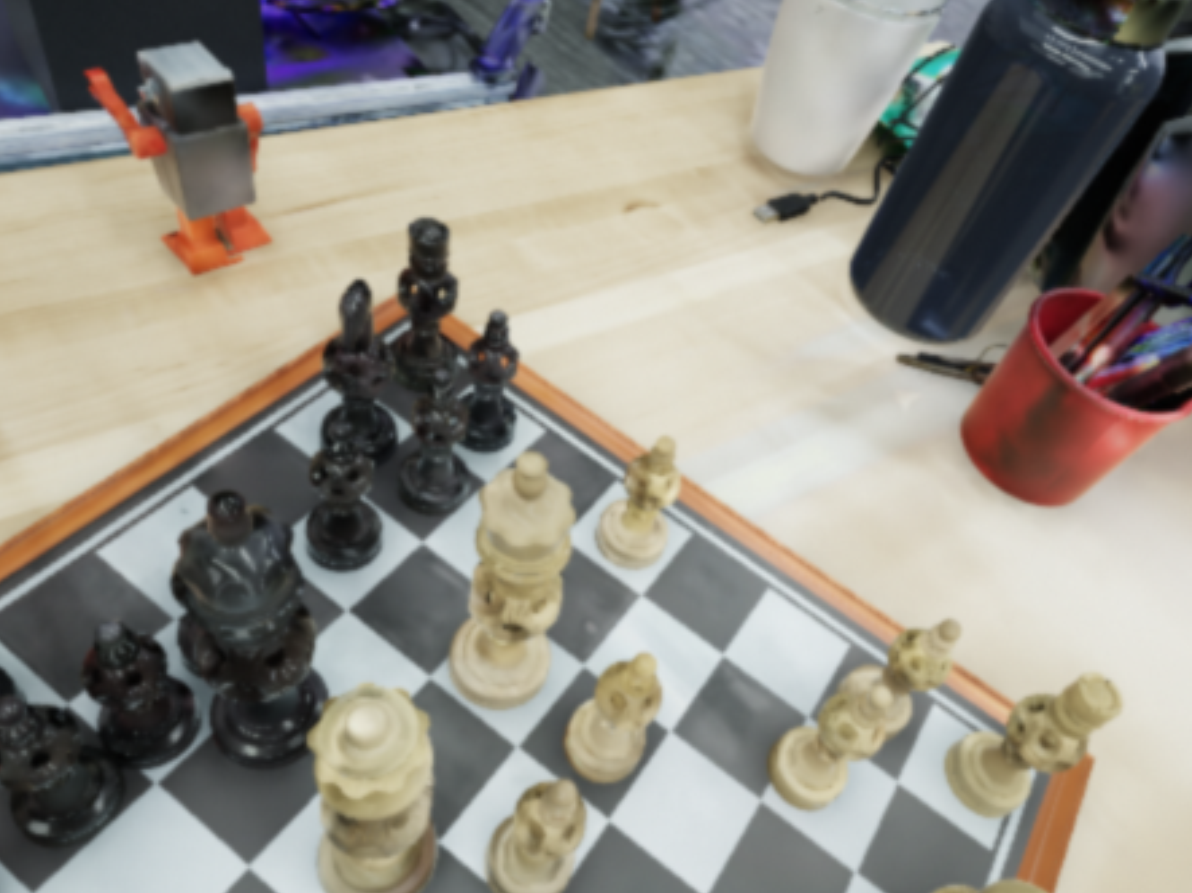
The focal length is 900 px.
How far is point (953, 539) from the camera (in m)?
0.45
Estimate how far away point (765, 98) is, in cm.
59.3
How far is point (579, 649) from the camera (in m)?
0.34
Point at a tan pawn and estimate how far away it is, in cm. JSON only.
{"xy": [590, 746], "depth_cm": 30.6}
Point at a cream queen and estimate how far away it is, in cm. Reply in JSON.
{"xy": [378, 792], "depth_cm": 20.9}
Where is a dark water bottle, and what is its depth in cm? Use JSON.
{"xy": [1031, 84], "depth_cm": 41.3}
